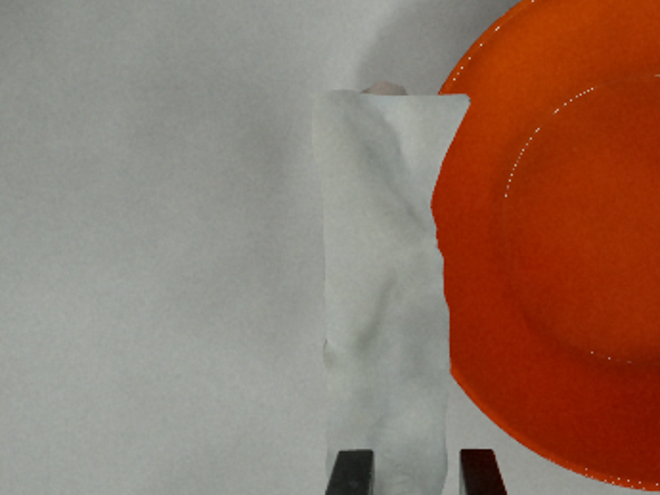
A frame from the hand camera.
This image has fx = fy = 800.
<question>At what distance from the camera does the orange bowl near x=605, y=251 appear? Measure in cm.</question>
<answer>31.3 centimetres</answer>
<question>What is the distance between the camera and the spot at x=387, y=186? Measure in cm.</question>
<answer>16.6 centimetres</answer>
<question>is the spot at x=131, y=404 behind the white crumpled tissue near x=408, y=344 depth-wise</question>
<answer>yes</answer>
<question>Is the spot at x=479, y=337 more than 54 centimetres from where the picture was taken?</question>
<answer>no</answer>
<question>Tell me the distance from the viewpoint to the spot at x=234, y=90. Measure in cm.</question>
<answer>35.2 centimetres</answer>
